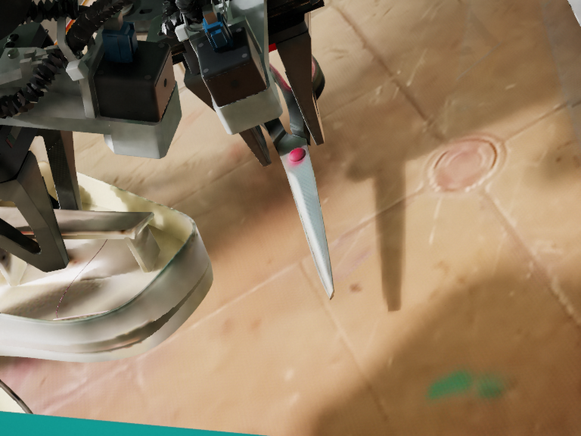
distance from camera to the spot at 160,91:
92.5 cm
distance from camera to the spot at 182,247:
95.9 cm
distance camera to the spot at 10,198:
96.4 cm
